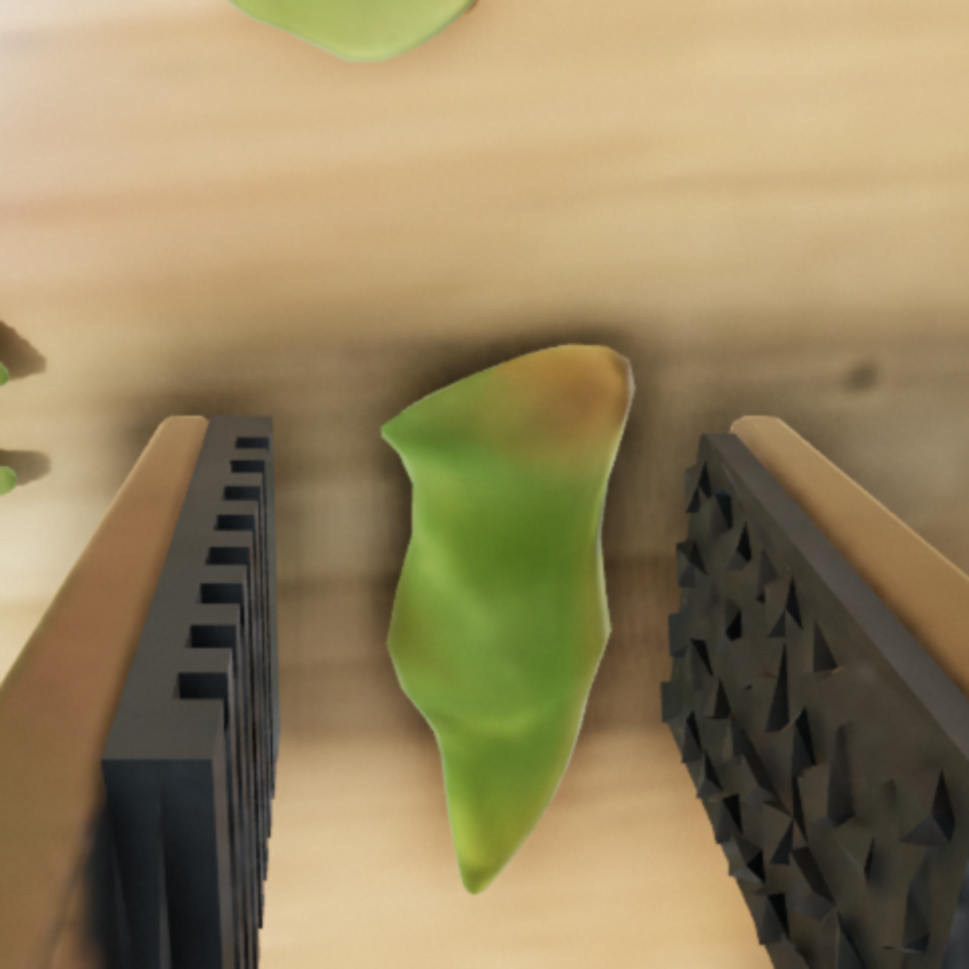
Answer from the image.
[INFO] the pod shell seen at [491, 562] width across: 1.6 cm
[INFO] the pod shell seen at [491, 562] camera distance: 8.5 cm
